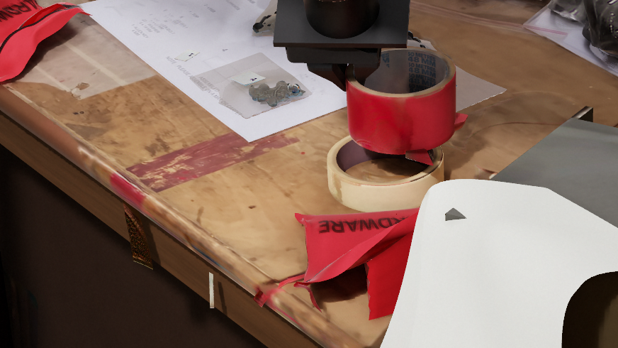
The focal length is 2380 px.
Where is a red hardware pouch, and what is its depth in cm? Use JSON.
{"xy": [346, 239], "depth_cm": 181.4}
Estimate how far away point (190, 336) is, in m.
2.198
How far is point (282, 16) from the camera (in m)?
1.823
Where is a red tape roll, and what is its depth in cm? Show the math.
Location: (424, 111)
Edge pixels: (347, 109), (455, 103)
Span in pixels = √((455 − 347)² + (109 − 103)²) = 108 px
Physical span ≈ 8.6 cm
Distance = focal length × physical span / span in pixels = 2380 × 8.6 / 108 = 189.5 cm
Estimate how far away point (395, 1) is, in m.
1.822
